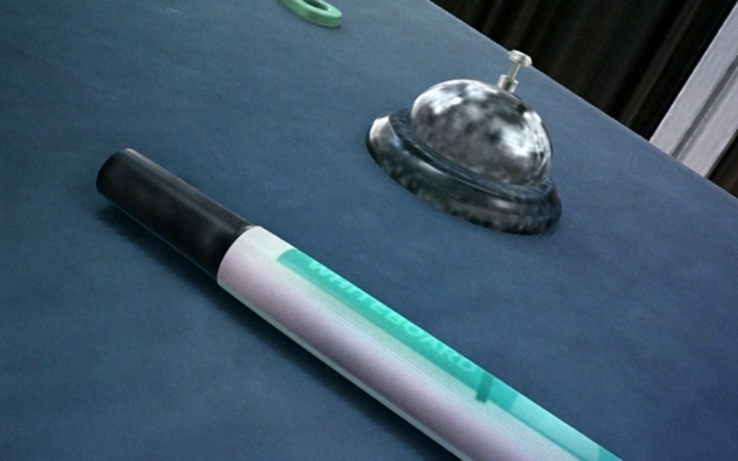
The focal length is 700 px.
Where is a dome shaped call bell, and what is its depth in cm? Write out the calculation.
Location: (486, 151)
Edge pixels: (439, 83), (507, 233)
Size in pixels = √((507 - 439)² + (233 - 83)²) = 165 px
Real size ≈ 6.4 cm
Distance from the camera = focal length · real size / size in pixels = 700 · 6.4 / 165 = 27.2 cm
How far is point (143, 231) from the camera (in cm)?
17.4
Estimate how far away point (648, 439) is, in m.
0.18
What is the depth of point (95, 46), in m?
0.26
